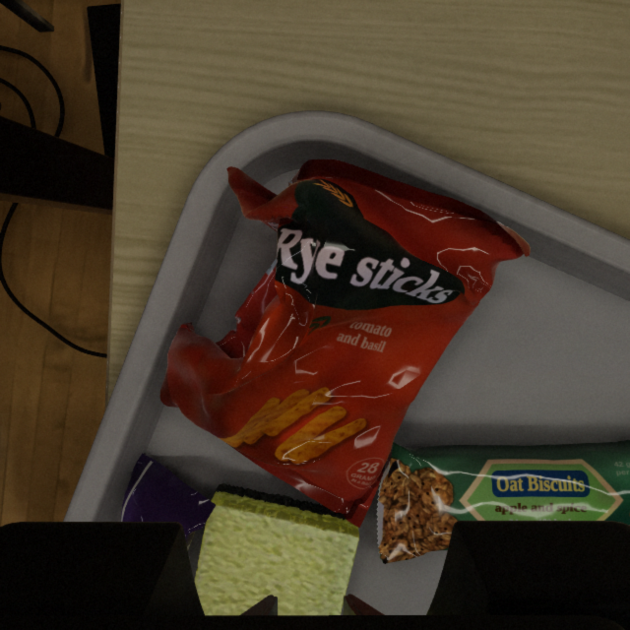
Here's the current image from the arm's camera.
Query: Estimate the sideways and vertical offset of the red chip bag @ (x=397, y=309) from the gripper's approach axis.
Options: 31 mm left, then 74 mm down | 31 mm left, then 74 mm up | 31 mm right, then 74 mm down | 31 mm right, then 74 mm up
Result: 31 mm right, then 74 mm up
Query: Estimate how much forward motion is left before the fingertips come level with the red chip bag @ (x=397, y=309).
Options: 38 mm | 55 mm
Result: 55 mm
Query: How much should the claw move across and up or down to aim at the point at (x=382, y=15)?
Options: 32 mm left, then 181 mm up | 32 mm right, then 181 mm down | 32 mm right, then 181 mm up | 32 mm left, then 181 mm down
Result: 32 mm right, then 181 mm up
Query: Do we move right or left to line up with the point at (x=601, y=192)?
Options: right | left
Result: right
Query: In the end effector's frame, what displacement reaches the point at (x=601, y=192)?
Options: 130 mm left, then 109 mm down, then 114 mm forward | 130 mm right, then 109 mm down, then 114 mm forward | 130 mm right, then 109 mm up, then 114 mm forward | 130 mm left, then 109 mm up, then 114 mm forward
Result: 130 mm right, then 109 mm up, then 114 mm forward
